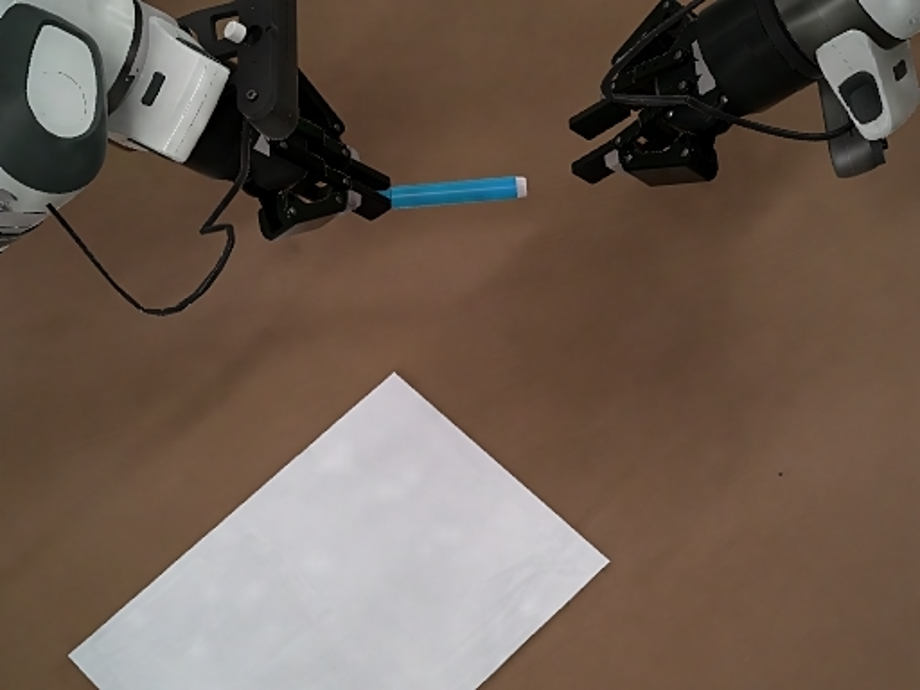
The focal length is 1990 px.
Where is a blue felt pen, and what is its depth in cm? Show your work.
Position in the image: (399, 196)
Edge pixels: (390, 198), (526, 186)
Apparent span = √((526 - 390)² + (198 - 186)²) = 137 px
Real span ≈ 9.3 cm
Distance = focal length × real span / apparent span = 1990 × 9.3 / 137 = 135.1 cm
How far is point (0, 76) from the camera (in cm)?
109.2
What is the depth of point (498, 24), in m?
1.567
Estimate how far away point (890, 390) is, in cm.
137.6
